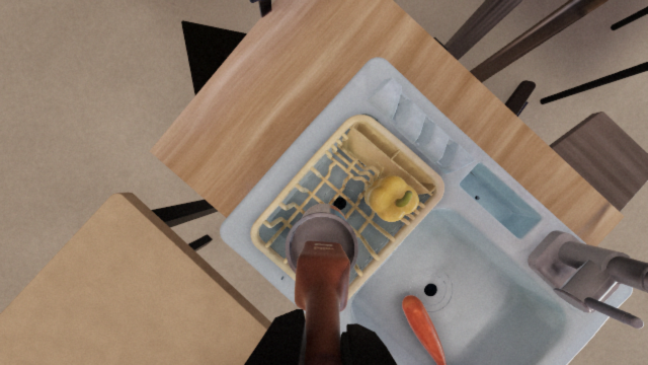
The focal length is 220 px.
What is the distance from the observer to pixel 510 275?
285 millimetres

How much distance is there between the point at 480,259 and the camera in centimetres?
29.9

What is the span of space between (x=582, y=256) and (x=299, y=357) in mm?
288

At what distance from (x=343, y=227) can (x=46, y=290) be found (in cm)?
51.0

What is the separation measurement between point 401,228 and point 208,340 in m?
0.365

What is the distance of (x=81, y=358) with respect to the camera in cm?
36.0

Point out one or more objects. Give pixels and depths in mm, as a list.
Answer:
- brown bottle (323, 325): 91 mm
- gray faucet handle (604, 309): 176 mm
- yellow bell pepper (384, 201): 215 mm
- orange red carrot (412, 308): 274 mm
- yellow dish rack (375, 140): 253 mm
- gray faucet spout (638, 277): 173 mm

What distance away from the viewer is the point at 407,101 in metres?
0.220

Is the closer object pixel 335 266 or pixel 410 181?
pixel 335 266

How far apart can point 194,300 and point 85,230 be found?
208mm

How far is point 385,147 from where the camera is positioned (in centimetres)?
24.9

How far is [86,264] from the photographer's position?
0.355 metres

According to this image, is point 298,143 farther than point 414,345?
No

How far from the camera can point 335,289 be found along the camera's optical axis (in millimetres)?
123

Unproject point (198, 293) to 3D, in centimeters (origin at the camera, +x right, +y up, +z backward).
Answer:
(-20.3, -18.0, -35.7)

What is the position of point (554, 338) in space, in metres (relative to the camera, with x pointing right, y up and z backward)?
(0.259, -0.175, -0.247)

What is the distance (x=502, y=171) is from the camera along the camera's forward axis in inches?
9.33

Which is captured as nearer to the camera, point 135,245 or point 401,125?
point 401,125
